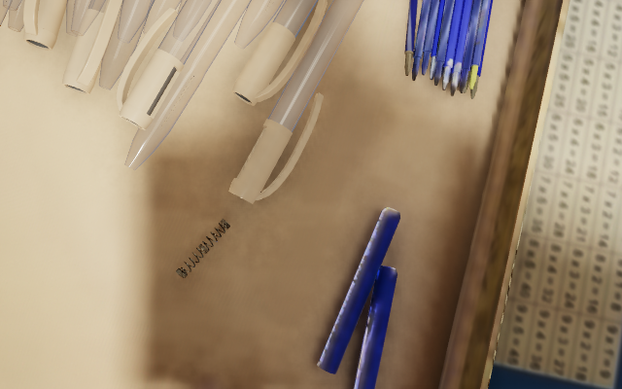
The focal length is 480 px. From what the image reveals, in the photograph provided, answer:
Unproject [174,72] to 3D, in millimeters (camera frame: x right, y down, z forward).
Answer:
(-45, -40, 159)

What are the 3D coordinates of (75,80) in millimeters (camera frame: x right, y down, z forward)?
(-80, -39, 164)

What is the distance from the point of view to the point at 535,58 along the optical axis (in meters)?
0.149

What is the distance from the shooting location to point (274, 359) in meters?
0.161

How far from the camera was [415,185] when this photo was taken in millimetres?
168

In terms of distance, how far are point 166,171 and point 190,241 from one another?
0.026 m

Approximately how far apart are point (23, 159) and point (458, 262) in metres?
0.157

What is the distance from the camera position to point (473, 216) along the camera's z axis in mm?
166

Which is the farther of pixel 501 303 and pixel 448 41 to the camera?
pixel 448 41

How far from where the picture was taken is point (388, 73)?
17.2 centimetres

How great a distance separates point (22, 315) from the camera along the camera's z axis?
0.163m

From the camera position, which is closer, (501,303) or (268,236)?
(501,303)

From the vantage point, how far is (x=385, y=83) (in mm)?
172

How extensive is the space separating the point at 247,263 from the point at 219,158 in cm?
3.8

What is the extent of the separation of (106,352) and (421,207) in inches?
4.65

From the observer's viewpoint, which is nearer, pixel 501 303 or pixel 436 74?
pixel 501 303

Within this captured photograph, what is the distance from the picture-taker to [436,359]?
0.161 metres
